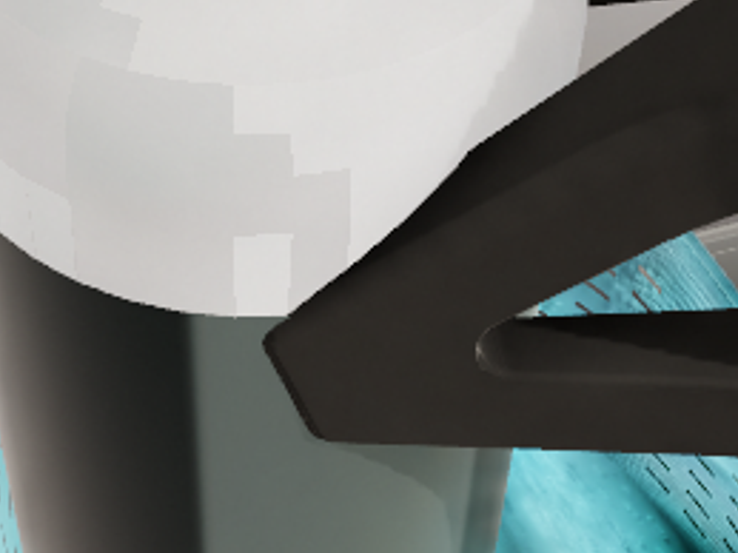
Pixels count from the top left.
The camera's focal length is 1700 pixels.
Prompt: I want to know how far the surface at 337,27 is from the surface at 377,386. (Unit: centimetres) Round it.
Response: 3 cm

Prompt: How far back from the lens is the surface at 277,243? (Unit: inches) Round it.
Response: 5 in

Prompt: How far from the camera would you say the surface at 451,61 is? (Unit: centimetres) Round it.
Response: 11 cm

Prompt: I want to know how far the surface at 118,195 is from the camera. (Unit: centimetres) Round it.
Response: 11 cm

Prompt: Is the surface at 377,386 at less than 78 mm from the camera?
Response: No

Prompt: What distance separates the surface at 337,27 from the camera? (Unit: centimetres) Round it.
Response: 11 cm

